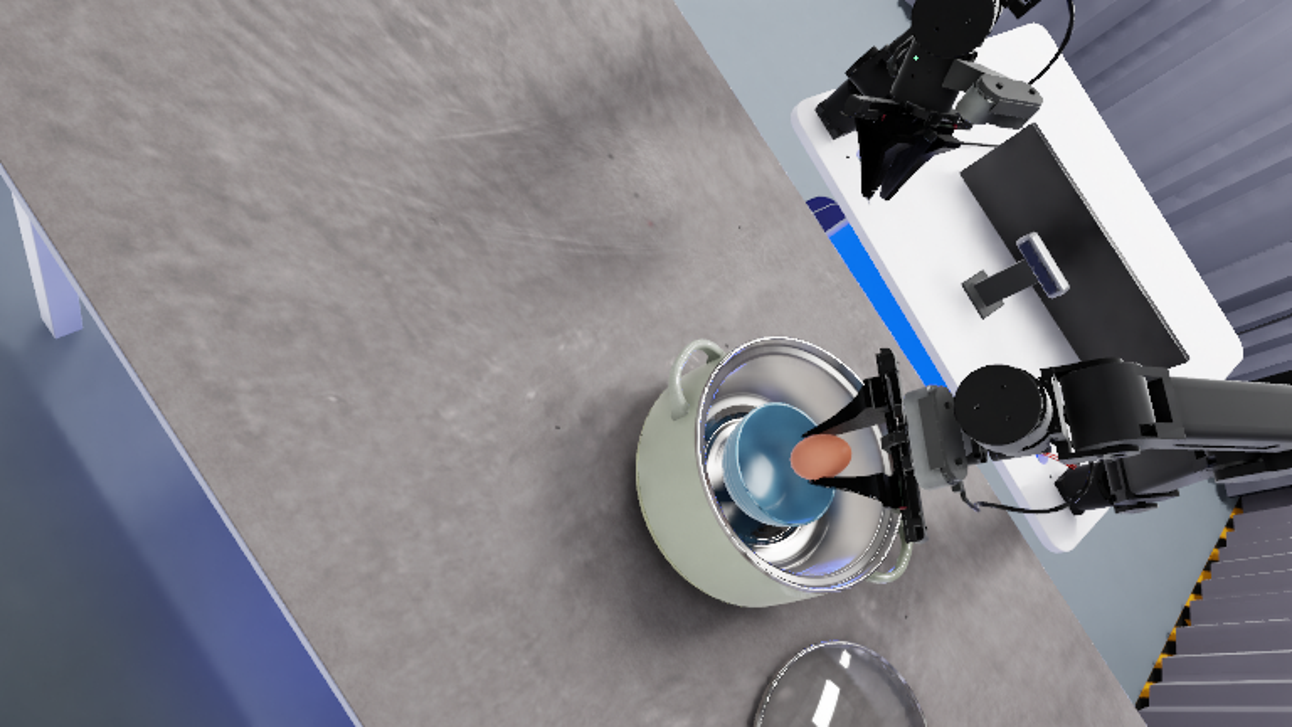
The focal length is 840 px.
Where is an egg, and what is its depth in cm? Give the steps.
Location: (820, 456)
Endpoints: (790, 456), (850, 456)
Size in pixels = 850 − 790 = 60 px
True size ≈ 5.4 cm
Depth = focal length × true size ÷ size in pixels = 840 × 5.4 ÷ 60 = 75.6 cm
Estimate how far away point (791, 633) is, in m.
0.86
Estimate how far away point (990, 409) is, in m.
0.63
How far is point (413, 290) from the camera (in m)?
0.78
